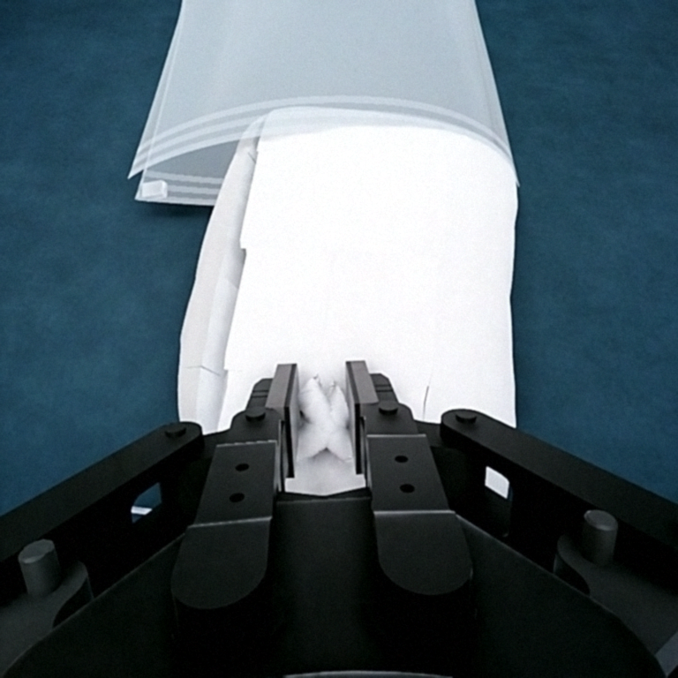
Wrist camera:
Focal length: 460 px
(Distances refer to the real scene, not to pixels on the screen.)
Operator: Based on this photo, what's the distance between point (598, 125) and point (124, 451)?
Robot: 316mm.
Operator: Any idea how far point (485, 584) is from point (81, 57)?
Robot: 386mm.
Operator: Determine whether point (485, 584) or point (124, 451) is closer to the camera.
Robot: Point (485, 584).
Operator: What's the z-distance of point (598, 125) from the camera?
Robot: 284mm.
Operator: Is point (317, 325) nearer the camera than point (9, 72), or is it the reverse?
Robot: Point (317, 325).
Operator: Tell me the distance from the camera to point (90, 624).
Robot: 62mm.
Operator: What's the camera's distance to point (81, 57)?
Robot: 312mm.
